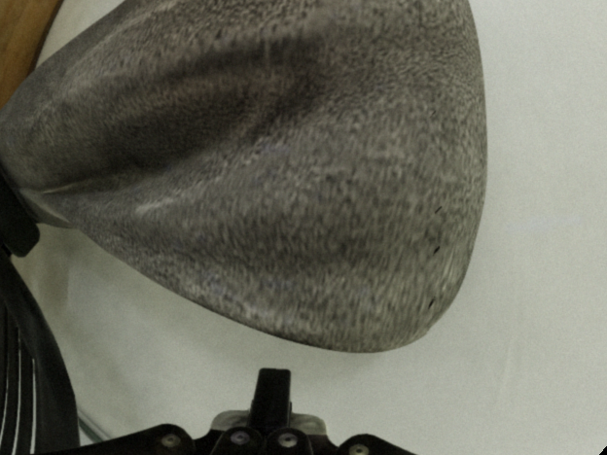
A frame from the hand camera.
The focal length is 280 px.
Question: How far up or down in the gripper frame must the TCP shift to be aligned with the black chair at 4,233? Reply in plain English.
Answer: It's 37 millimeters up.

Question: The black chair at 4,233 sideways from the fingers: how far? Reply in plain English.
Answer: Probably 336 millimeters to the left.

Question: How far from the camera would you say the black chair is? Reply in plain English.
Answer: 191 millimeters, roughly.

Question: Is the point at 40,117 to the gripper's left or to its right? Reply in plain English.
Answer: Left, judging by the image.

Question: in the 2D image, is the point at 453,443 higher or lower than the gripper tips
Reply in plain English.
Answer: The point at 453,443 is lower in the 2D image.

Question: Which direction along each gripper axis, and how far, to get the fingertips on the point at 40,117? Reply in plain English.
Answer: You'd move 143 millimeters to the left, 126 millimeters up and 7 millimeters forward.

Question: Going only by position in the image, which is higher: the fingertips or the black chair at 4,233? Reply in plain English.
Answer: In the image, the black chair at 4,233 appears higher than the fingertips.

